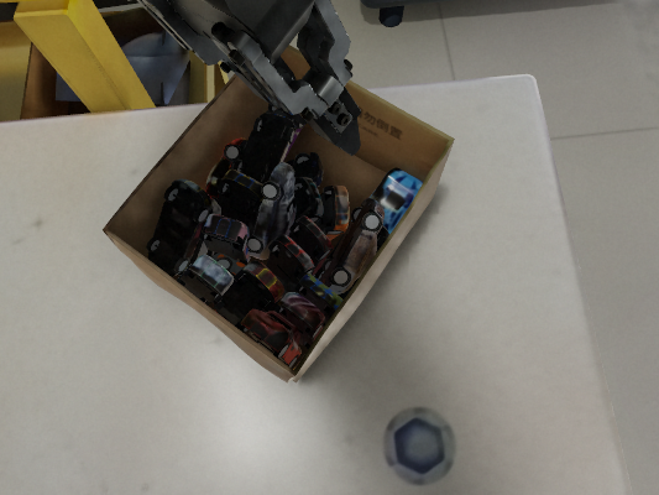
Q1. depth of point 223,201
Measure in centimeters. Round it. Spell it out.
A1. Thirty-three centimetres.

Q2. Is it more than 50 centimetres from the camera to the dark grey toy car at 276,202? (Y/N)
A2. N.

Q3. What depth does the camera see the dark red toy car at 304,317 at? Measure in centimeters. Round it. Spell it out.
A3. Twenty-eight centimetres.

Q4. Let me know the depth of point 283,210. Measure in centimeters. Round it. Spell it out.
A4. Thirty-one centimetres.

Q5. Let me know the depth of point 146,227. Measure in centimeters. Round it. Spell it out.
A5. Thirty-two centimetres.

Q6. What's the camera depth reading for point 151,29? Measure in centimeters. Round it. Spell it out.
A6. Sixty-eight centimetres.

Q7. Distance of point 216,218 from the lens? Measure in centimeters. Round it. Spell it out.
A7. Thirty centimetres.

